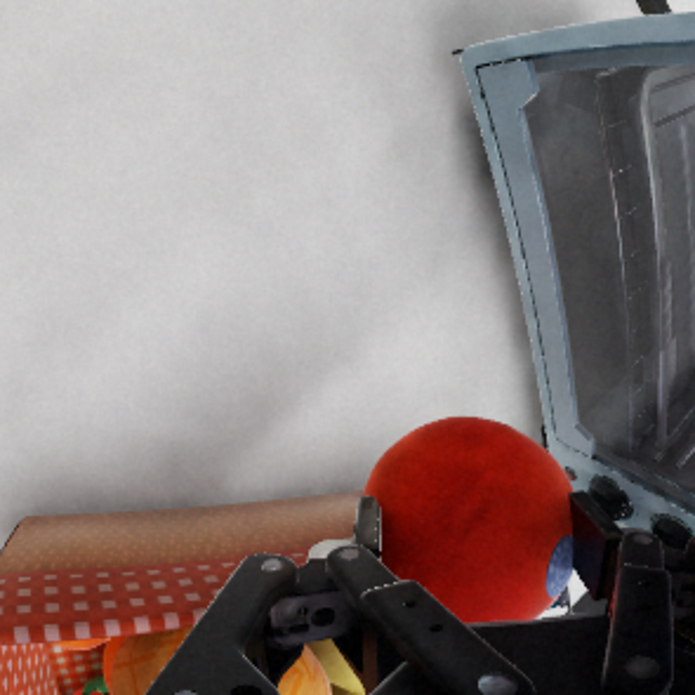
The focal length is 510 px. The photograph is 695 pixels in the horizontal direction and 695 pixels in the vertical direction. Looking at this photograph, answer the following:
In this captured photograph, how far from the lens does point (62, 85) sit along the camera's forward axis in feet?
0.548

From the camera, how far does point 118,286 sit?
205mm

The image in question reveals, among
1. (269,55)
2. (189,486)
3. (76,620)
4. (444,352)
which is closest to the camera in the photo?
(76,620)

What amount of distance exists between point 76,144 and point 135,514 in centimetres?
17.4

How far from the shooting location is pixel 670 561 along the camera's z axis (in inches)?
4.12

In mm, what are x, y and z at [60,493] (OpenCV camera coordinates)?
(-141, 68, 212)

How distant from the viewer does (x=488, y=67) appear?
0.208 m

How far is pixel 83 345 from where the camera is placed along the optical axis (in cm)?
20.3

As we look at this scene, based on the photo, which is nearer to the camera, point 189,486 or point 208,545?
point 208,545

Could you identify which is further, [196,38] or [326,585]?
[196,38]

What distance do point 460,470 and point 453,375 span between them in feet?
0.589

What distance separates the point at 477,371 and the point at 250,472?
16.0 cm

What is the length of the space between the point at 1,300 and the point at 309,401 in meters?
0.163

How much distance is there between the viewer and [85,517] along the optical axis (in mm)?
216

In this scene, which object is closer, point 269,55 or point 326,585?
point 326,585

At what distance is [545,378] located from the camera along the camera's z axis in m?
0.308

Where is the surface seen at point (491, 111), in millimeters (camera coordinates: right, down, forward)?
(69, -117, 225)

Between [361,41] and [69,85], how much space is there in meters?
0.139

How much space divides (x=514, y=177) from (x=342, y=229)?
0.091 metres

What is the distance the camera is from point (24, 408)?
7.68 inches

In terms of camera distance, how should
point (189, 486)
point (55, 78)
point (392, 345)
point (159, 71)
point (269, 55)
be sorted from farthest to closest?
point (392, 345) → point (189, 486) → point (269, 55) → point (159, 71) → point (55, 78)

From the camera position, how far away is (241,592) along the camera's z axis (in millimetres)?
97

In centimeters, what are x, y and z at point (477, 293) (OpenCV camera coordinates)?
(8.0, -3.4, 30.6)
